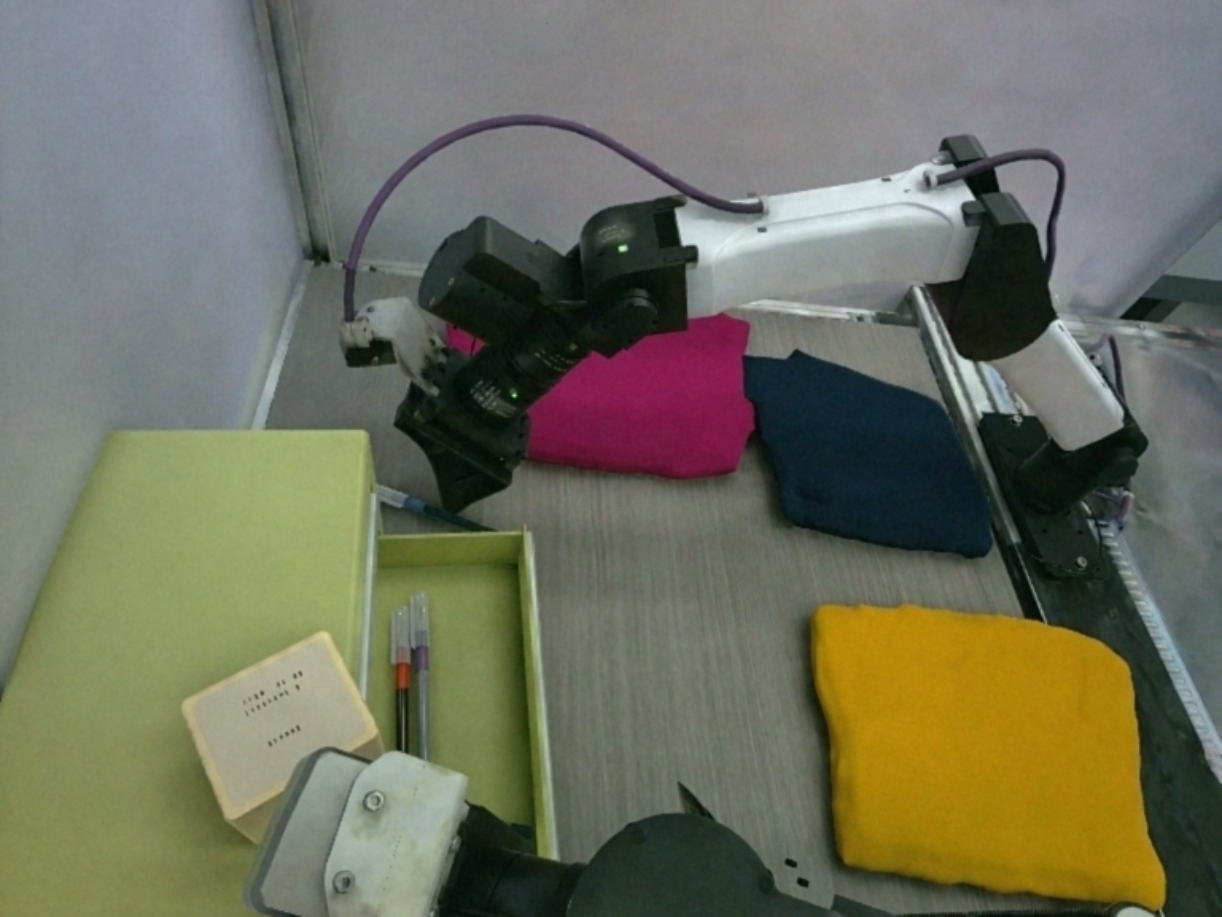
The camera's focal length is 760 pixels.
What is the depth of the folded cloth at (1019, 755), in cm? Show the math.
Actual size ≈ 25.9 cm
Edges: (829, 734), (1139, 769)
Apparent size = √((1139 − 829)² + (769 − 734)²) = 312 px
Depth = focal length × actual size / apparent size = 760 × 25.9 / 312 = 63.1 cm
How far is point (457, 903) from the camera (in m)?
0.254
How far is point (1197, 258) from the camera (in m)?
1.121
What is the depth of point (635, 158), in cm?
48.7
